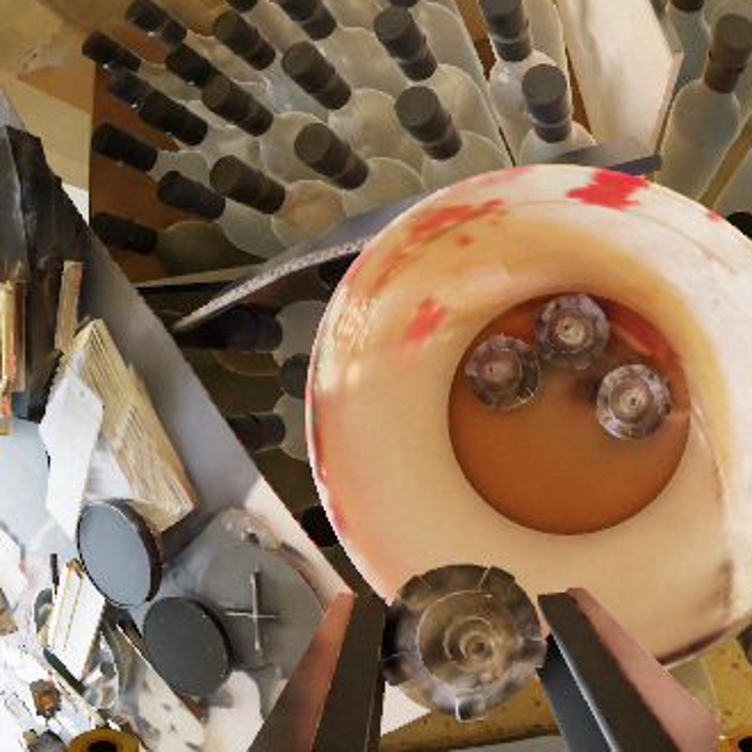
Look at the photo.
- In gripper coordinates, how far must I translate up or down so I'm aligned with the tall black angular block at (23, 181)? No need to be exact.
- up 19 centimeters
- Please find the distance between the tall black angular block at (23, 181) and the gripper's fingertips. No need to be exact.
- around 40 centimeters
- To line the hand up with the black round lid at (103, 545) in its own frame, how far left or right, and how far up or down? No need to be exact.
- left 22 centimeters and down 6 centimeters
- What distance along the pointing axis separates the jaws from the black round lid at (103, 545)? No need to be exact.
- around 20 centimeters
